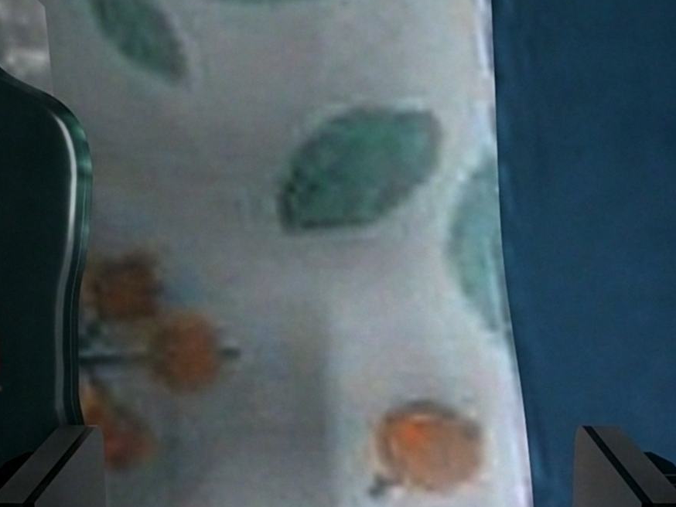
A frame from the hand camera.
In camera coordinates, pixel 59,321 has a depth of 16.5 cm.
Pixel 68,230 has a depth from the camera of 16.3 cm.
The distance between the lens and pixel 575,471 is 16.8 cm.
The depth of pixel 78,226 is 16.3 cm.
